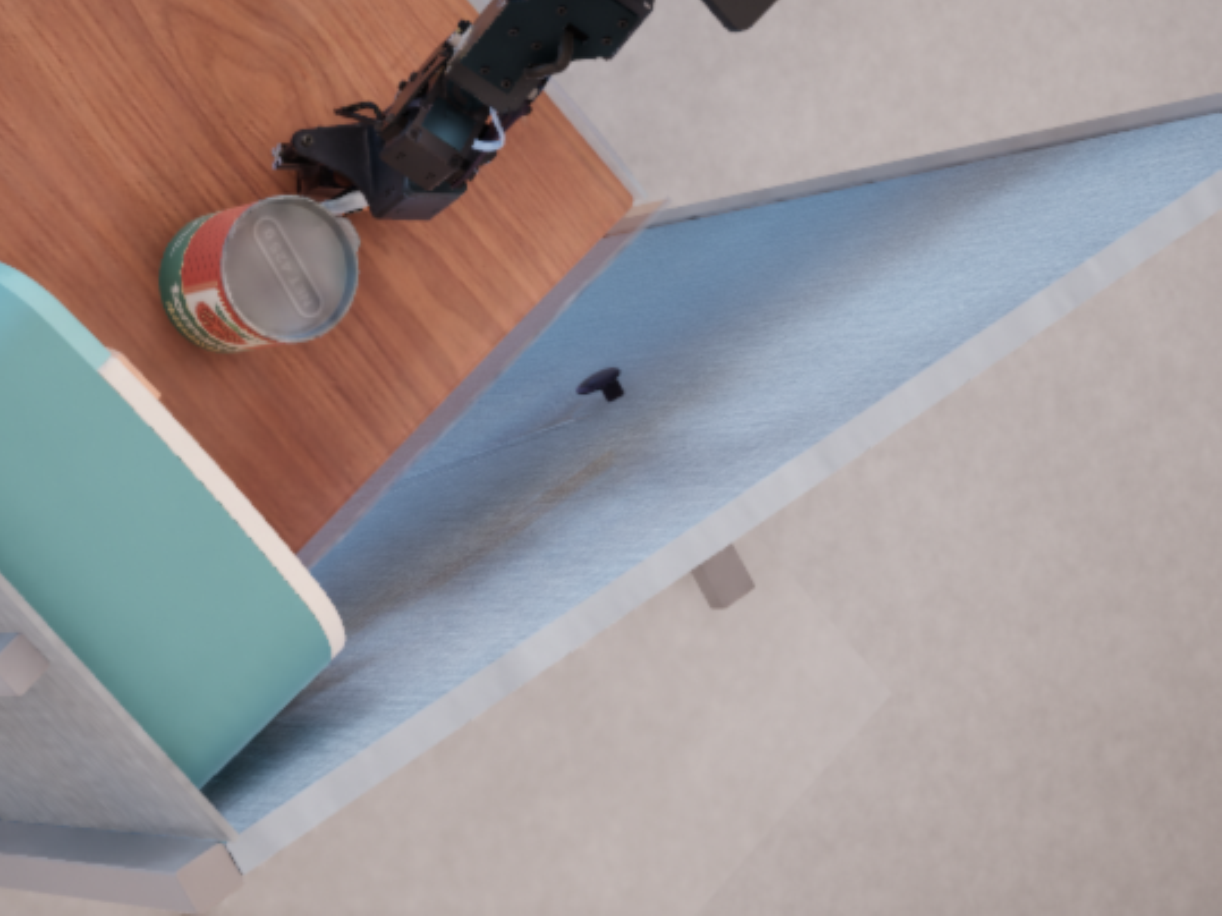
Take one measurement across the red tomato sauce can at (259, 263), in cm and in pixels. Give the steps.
True size ≈ 6.5 cm
Edges: (249, 204), (273, 346)
Size in the image = √((273 − 249)² + (346 − 204)²) = 144 px
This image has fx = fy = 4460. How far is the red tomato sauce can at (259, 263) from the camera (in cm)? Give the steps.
Depth = focal length × true size ÷ size in the image = 4460 × 6.5 ÷ 144 = 201.3 cm
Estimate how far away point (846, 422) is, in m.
1.959
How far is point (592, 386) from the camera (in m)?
2.267
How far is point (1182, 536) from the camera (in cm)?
310.8
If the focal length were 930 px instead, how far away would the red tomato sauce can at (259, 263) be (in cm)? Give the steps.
Depth = focal length × true size ÷ size in the image = 930 × 6.5 ÷ 144 = 42.0 cm
